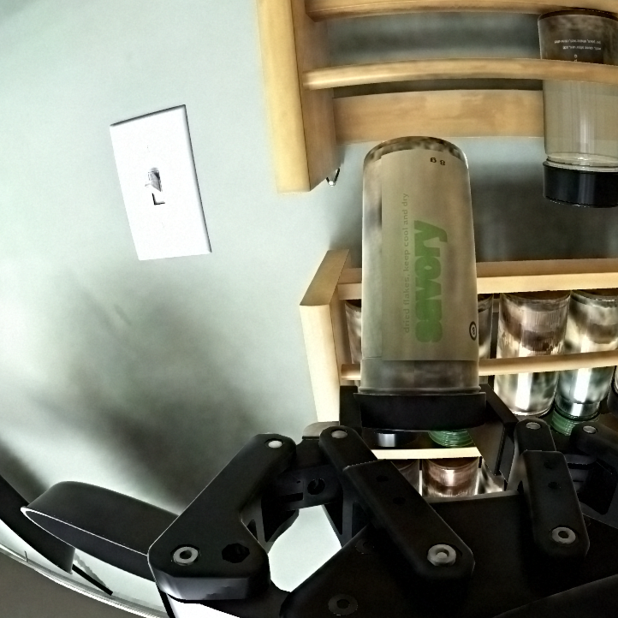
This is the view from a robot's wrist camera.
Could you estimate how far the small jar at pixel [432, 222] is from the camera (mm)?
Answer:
141 mm
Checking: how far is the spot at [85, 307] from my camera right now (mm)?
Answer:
376 mm
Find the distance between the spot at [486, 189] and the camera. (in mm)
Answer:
257 mm
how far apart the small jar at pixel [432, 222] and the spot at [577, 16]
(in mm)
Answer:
143 mm
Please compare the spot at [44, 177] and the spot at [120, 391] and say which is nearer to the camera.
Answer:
The spot at [44, 177]
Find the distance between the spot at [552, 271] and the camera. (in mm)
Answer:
215 mm
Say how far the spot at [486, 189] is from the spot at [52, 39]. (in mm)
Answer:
369 mm
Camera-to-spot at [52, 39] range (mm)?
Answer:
264 mm
